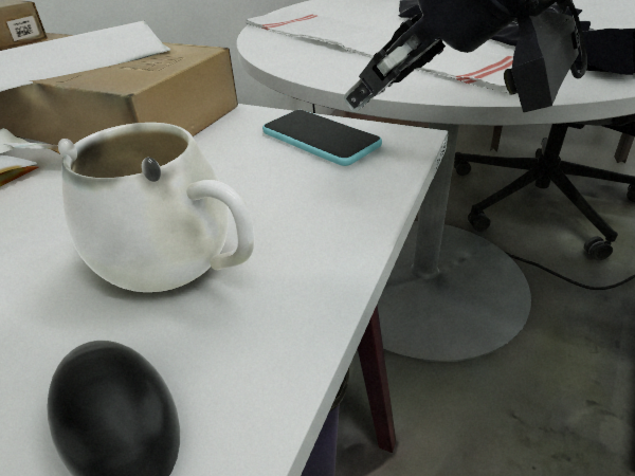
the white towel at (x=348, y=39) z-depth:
82 cm
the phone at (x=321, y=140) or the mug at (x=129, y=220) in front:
the mug
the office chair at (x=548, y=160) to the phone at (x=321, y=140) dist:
138 cm
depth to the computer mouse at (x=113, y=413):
22 cm
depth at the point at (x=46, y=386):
28 cm
